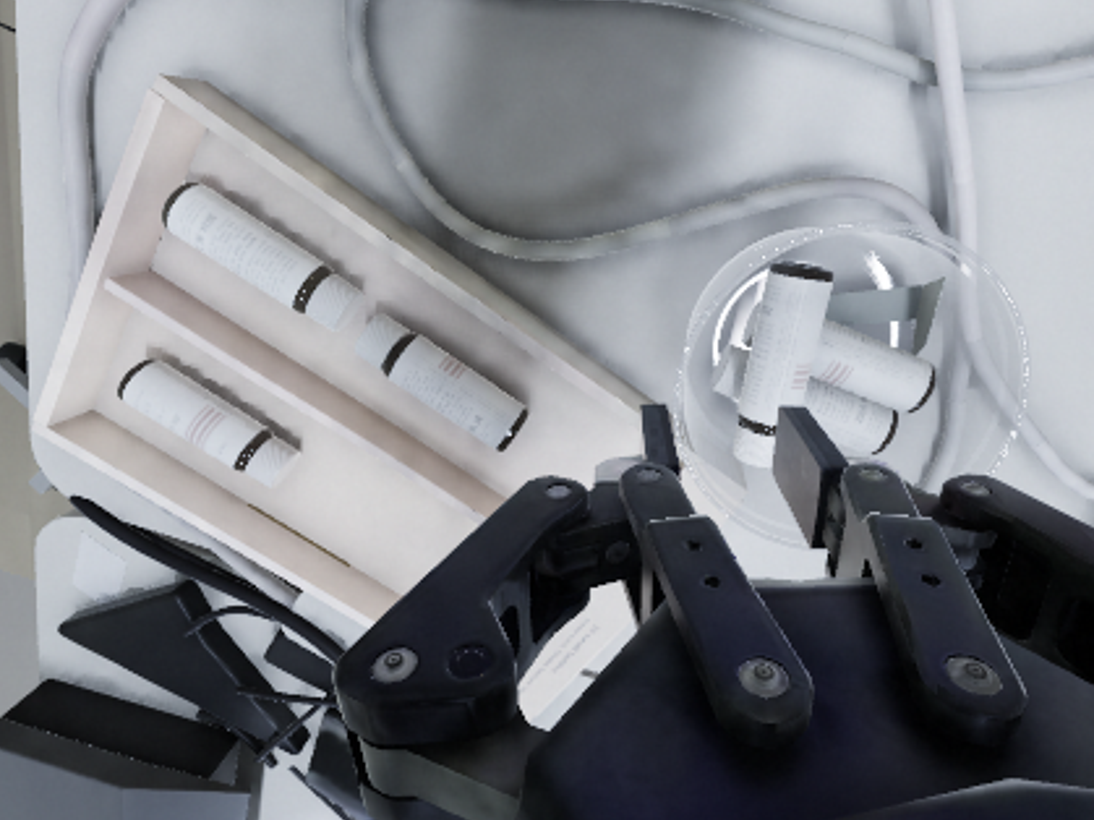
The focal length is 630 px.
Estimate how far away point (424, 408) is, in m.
0.299
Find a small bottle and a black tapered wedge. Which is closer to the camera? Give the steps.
Small bottle: pixel (776, 379), depth ≈ 23.3 cm
Black tapered wedge: pixel (150, 630), depth ≈ 34.7 cm
Comparison: 23.3 < 34.7
Closer: small bottle
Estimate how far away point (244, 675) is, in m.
0.361
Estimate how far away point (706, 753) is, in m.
0.073
